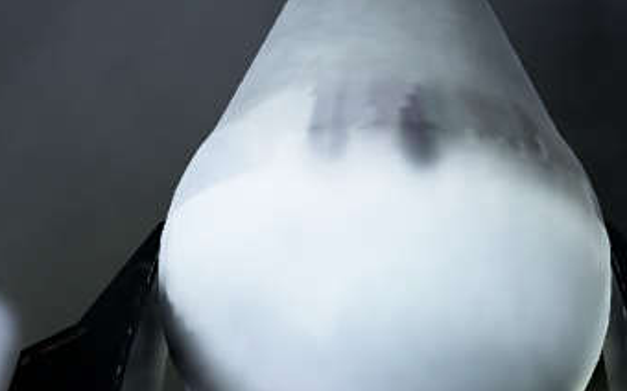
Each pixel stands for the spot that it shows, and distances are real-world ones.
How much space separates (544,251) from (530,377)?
1.4cm

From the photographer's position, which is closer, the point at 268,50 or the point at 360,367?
the point at 360,367

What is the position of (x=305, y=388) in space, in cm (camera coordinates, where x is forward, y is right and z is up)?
(14.8, -0.1, -2.1)

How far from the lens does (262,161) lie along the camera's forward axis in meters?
0.153

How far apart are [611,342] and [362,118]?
43mm

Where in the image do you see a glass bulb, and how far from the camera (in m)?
[336,220], 0.146 m

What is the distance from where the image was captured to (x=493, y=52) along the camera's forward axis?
16.8 cm

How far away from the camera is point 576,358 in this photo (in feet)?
0.509

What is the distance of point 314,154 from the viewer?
5.90 inches

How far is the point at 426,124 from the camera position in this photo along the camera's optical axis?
0.494 ft

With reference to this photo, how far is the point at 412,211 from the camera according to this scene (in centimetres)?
14.5

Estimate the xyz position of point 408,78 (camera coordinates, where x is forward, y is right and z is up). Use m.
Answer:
(0.157, 0.011, 0.014)

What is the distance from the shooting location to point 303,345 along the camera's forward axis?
14.6 cm

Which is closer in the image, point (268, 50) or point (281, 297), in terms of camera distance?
point (281, 297)

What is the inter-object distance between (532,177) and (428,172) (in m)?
0.013

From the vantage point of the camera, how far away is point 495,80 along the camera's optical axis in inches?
6.40
